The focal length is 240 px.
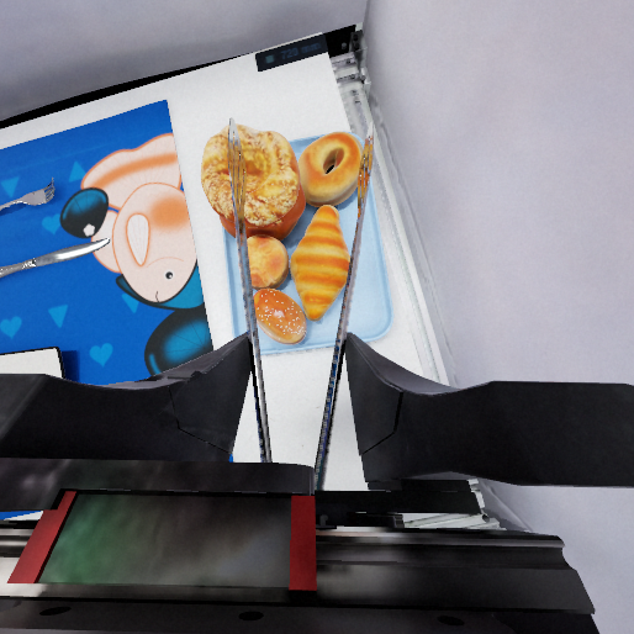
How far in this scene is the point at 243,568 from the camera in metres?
0.022

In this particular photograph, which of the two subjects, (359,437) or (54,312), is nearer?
(359,437)

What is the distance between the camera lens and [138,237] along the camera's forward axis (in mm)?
359

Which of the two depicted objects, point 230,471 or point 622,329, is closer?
point 230,471

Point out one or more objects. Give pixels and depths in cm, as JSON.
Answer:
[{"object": "silver fork", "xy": [41, 199], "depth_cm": 36.9}, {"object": "yellow orange croissant", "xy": [312, 263], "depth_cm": 30.0}, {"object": "blue cartoon placemat", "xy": [149, 276], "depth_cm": 34.9}, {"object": "oval brown bread", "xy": [274, 304], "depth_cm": 29.4}]

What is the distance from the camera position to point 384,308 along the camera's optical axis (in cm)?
33.5

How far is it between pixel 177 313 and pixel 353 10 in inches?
21.22

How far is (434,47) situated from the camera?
0.953ft

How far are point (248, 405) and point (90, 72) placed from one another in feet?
1.921

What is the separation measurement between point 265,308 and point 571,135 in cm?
28.8

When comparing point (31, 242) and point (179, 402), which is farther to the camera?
point (31, 242)

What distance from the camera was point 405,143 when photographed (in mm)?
382

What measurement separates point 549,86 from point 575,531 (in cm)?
38.6

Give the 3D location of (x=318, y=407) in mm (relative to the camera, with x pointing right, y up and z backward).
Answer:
(-1, -130, -319)

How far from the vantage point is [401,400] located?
0.065m

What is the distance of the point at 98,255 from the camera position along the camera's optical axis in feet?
1.164

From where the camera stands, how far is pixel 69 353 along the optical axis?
329 millimetres

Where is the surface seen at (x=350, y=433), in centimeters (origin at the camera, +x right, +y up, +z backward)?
(4.3, -16.2, -31.3)
